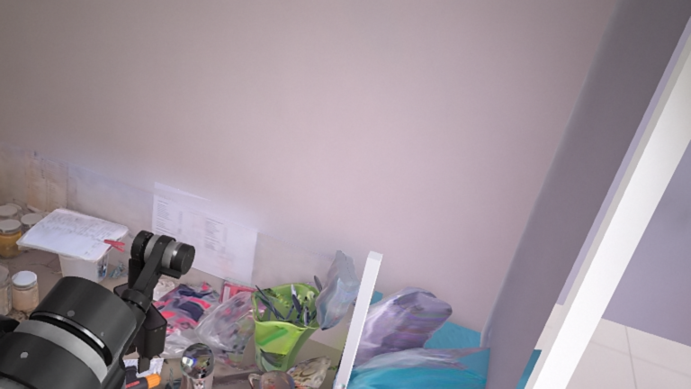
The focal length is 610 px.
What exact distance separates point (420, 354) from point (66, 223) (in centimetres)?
99.4

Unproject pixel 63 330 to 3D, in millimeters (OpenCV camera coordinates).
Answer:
(-264, 128, 568)

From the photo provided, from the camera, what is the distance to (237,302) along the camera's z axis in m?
1.533

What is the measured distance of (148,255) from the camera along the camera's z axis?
1.089 metres

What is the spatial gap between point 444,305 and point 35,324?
95.3 cm

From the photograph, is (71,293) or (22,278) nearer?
(71,293)

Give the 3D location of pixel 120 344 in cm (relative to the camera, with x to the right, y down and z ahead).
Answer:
(-22.9, 15.2, 61.7)

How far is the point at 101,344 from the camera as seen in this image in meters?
0.591

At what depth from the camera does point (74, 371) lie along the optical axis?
0.554m

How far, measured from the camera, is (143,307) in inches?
40.75

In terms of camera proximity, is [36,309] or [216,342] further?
[216,342]

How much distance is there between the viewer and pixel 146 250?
3.572 ft

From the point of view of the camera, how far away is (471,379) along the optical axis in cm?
119.0

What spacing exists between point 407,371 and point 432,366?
0.053 m

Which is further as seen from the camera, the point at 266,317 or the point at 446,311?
the point at 266,317

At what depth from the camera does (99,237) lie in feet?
5.180

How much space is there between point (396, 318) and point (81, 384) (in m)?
0.843

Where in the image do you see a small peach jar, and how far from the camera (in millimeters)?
(31, 296), 1473 millimeters
